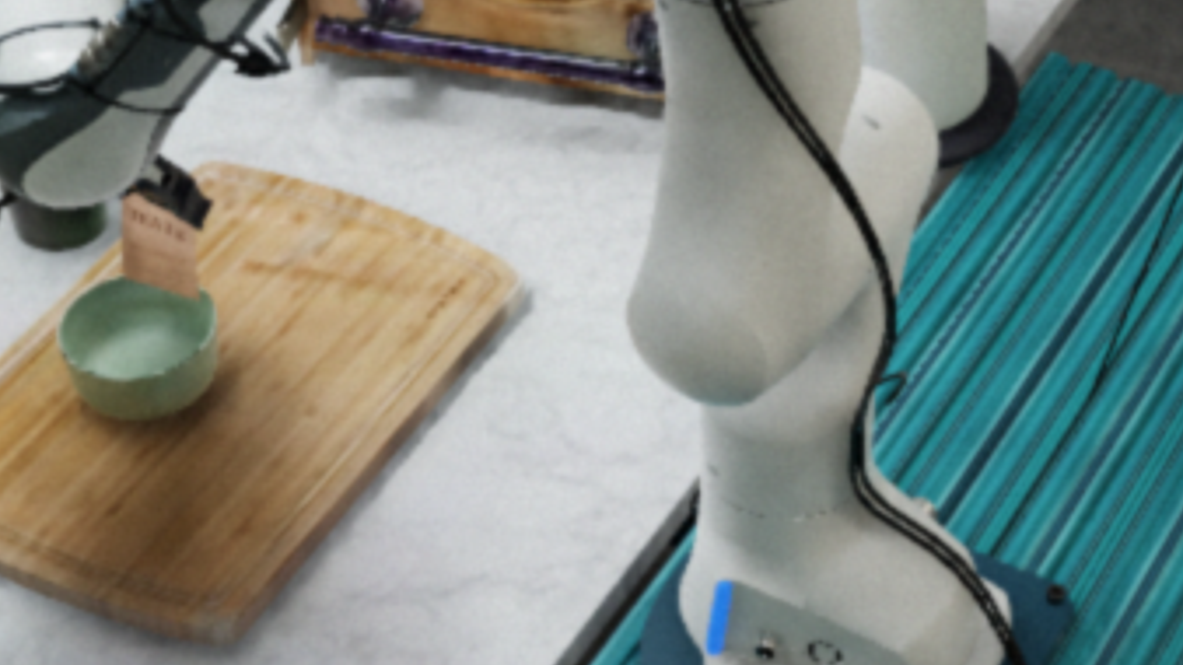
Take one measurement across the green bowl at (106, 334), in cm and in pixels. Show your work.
Physical size ≈ 11.9 cm
Opposite edges: (59, 346), (217, 346)
Apparent size = 217 - 59 = 158 px
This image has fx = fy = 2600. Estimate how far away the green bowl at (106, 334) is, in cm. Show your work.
Distance = focal length × physical size / apparent size = 2600 × 11.9 / 158 = 195.8 cm
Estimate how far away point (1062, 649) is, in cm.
178.0
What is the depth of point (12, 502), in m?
1.81
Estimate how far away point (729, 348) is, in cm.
143.2
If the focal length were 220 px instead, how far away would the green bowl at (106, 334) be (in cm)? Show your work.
Distance = focal length × physical size / apparent size = 220 × 11.9 / 158 = 16.6 cm
